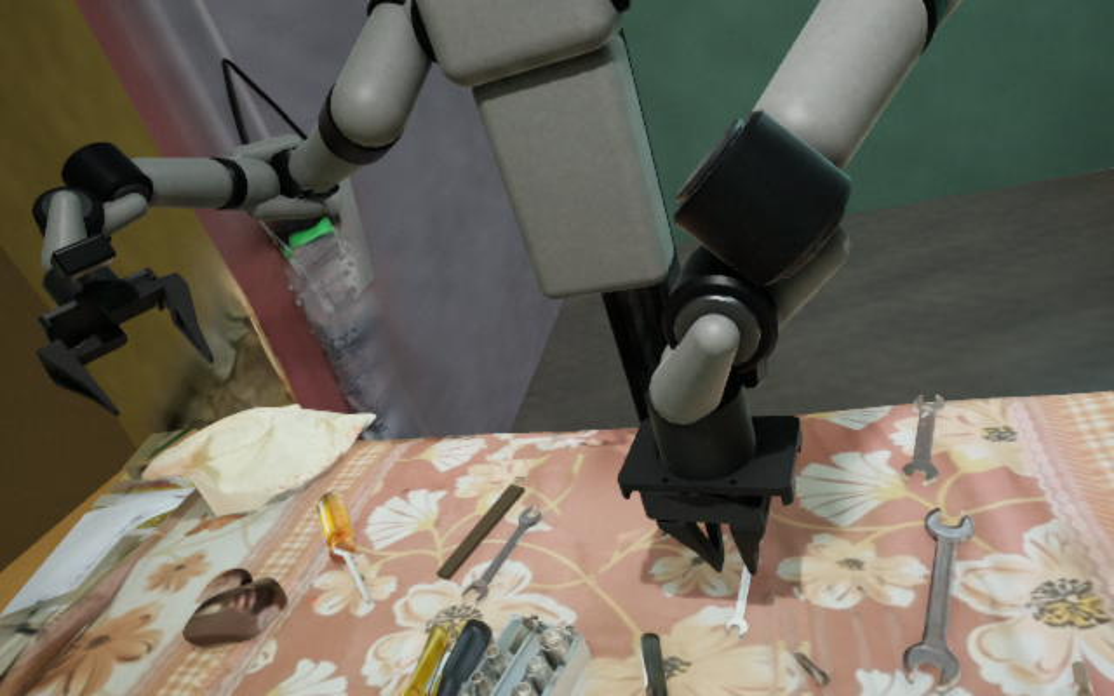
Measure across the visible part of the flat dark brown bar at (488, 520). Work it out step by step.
Physical size: about 10.9 cm
Edges: (441, 577), (518, 486)
Size in pixels = sqrt((518 - 441)^2 + (577 - 486)^2) = 119 px
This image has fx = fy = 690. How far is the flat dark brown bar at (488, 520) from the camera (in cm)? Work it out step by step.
Depth = focal length * physical size / size in pixels = 690 * 10.9 / 119 = 63.2 cm
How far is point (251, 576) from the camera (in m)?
0.640
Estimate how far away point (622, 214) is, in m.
0.795
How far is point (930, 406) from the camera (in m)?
0.570
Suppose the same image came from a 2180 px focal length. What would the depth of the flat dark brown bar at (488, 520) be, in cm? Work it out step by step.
Depth = focal length * physical size / size in pixels = 2180 * 10.9 / 119 = 199.7 cm
